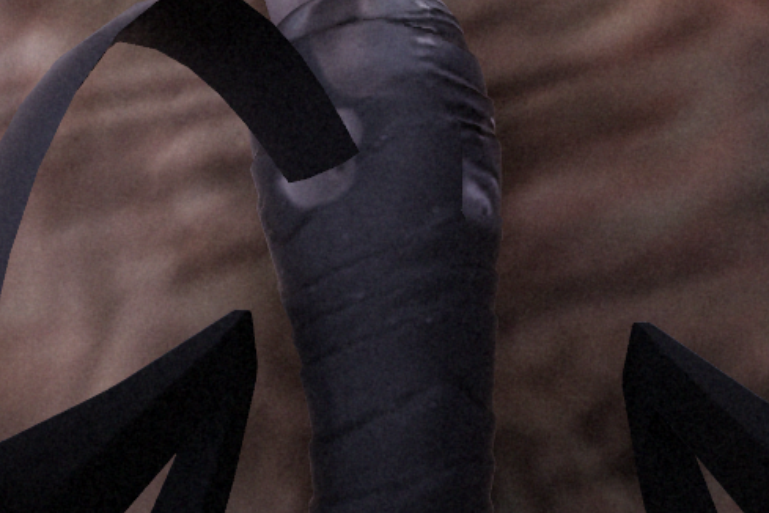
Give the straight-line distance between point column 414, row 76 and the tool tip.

48 millimetres, roughly.

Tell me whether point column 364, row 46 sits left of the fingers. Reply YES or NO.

YES

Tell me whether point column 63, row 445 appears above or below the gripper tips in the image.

In the image, point column 63, row 445 is below the gripper tips.

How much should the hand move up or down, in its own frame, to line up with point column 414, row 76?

The gripper should go 47 millimetres up.

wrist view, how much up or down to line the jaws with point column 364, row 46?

It's 51 millimetres up.

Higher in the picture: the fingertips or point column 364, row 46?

In the picture, point column 364, row 46 appears higher than the fingertips.

